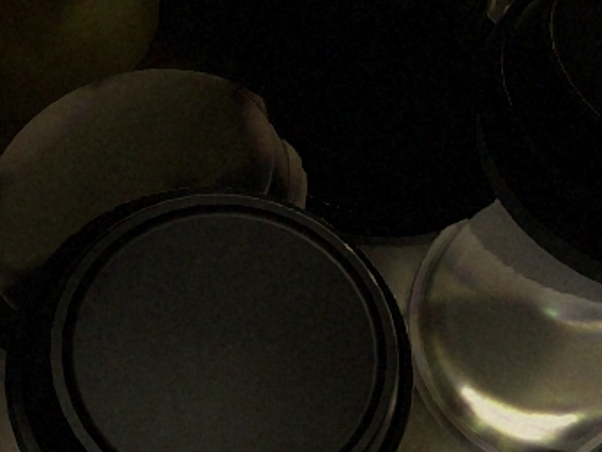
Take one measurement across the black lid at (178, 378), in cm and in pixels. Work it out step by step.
Physical span ≈ 9.1 cm
Edges: (5, 378), (414, 378)
Apparent span = 414 - 5 = 409 px
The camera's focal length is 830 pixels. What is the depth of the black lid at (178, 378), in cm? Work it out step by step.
Depth = focal length * physical span / apparent span = 830 * 9.1 / 409 = 18.5 cm
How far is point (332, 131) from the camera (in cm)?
23.2
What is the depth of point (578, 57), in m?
0.194
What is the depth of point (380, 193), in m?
0.229
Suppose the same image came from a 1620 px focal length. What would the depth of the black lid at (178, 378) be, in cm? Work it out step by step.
Depth = focal length * physical span / apparent span = 1620 * 9.1 / 409 = 36.0 cm
